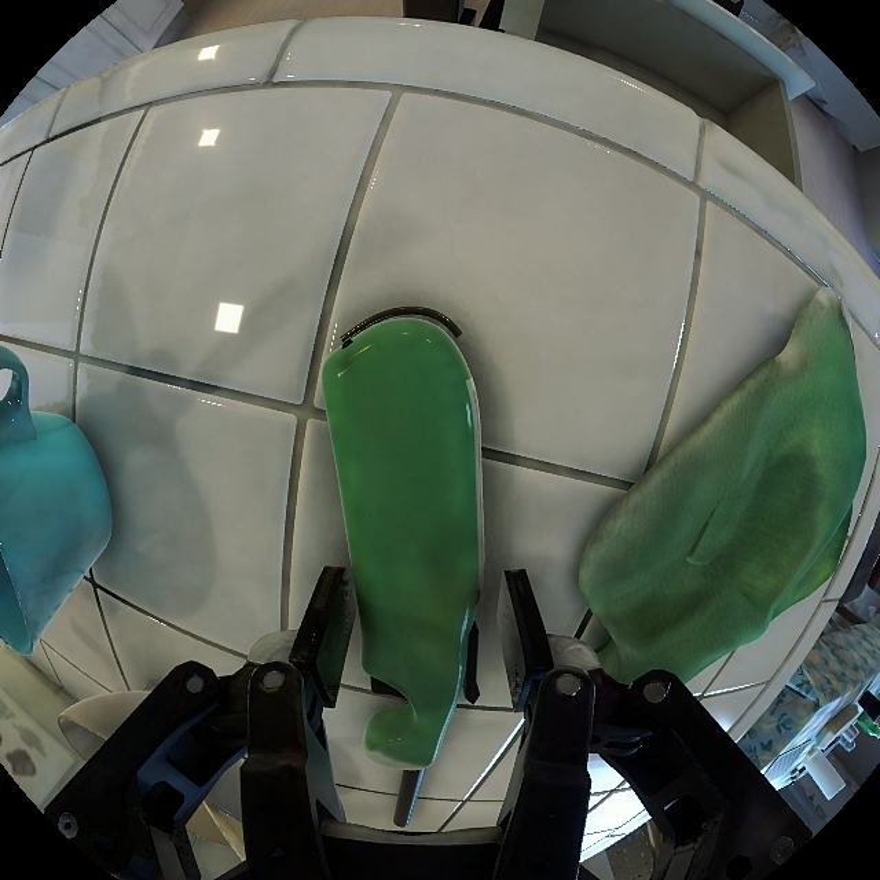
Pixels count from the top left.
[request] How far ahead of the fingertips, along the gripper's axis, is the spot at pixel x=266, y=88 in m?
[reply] Around 0.033 metres.
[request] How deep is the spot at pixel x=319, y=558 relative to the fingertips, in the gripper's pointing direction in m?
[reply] Around 0.008 metres.
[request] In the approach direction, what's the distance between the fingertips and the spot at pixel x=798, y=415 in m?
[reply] Around 0.006 metres.
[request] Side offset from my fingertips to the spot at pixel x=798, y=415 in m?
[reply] Right 0.139 metres.
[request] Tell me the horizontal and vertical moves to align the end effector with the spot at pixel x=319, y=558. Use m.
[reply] Left 0.036 metres, up 0.004 metres.
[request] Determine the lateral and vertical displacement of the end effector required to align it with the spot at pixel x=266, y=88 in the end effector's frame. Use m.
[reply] Left 0.058 metres, up 0.170 metres.
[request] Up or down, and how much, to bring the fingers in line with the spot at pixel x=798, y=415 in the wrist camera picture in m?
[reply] Up 0.057 metres.
